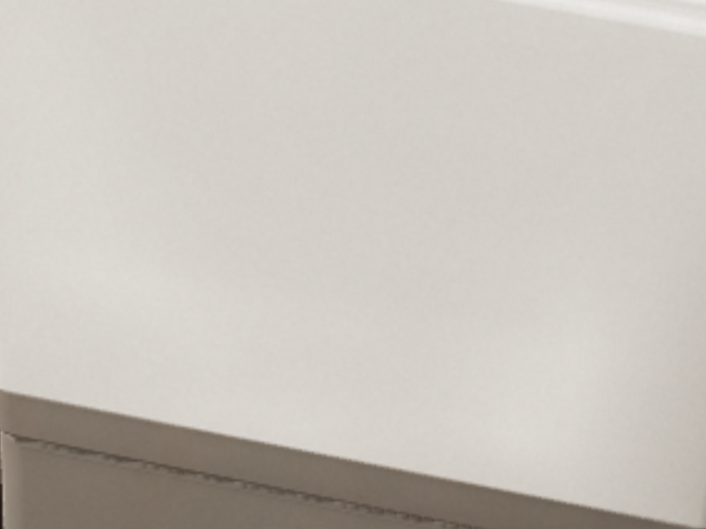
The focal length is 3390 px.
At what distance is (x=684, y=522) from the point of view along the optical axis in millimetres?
1361

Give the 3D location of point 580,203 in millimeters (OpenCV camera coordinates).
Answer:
(85, -23, 1264)

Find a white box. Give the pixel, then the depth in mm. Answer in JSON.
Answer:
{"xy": [430, 258], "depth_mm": 1300}

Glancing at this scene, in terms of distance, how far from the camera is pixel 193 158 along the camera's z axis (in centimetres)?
129.5

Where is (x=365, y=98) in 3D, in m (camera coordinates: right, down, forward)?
(0.005, -0.061, 1.255)

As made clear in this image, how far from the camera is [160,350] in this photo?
4.485 feet

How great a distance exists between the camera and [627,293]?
128.8 cm

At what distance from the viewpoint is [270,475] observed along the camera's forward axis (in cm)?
140.1

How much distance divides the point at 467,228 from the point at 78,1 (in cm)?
17.0

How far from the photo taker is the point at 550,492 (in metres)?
1.368

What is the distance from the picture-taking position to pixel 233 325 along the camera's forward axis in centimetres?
134.8

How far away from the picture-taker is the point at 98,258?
1.341m
